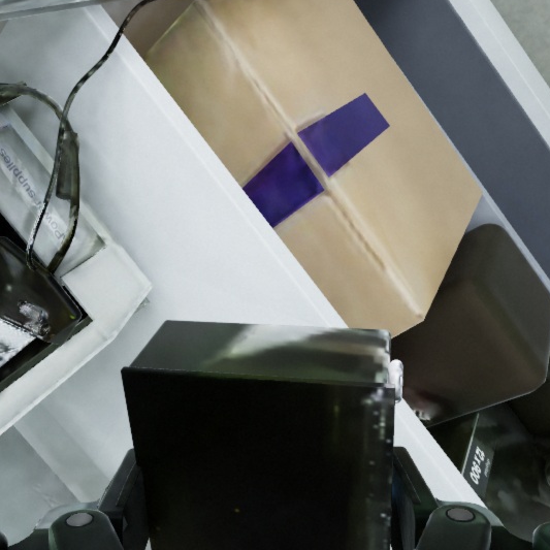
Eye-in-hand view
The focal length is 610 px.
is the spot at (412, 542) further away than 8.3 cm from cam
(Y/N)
Y.

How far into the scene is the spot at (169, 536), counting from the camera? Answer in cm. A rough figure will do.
16

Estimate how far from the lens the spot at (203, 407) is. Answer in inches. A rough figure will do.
5

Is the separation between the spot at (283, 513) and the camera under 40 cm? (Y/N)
Y.

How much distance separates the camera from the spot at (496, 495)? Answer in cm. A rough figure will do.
64

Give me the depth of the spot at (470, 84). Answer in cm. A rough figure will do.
113

